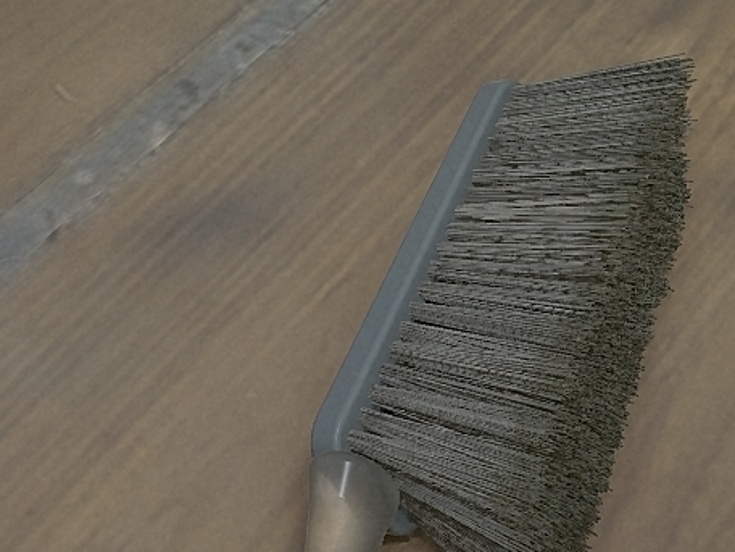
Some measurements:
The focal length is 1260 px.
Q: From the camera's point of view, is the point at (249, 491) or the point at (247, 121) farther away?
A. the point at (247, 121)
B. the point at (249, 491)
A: A
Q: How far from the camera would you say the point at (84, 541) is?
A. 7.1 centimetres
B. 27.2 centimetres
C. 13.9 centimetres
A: B
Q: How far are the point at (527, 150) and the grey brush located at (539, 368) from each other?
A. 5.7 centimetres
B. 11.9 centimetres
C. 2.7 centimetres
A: A
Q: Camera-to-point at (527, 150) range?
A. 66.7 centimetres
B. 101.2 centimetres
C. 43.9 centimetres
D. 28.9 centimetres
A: D
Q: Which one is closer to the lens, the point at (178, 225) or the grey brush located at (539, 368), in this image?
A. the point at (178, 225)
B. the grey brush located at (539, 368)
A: B
